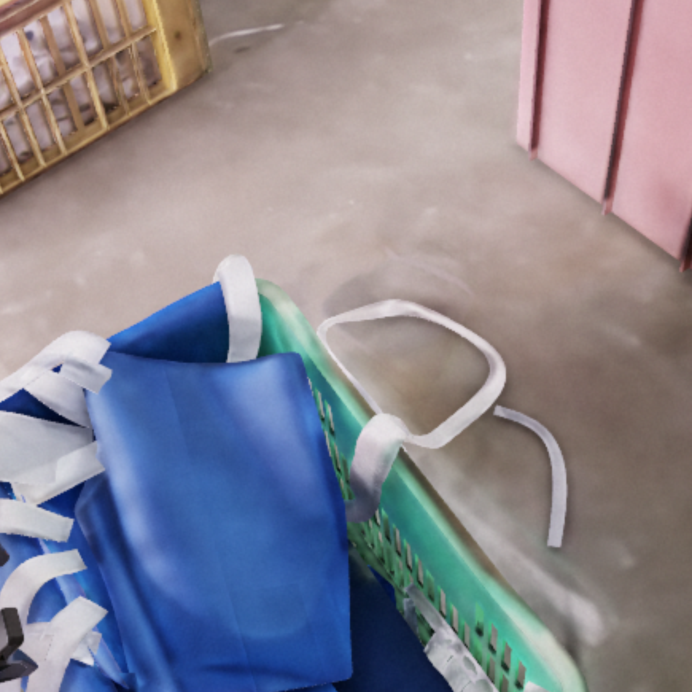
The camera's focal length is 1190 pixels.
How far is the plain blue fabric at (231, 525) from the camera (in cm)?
104.6
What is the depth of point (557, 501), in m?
1.216
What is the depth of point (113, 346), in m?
1.093
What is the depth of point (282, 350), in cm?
116.0
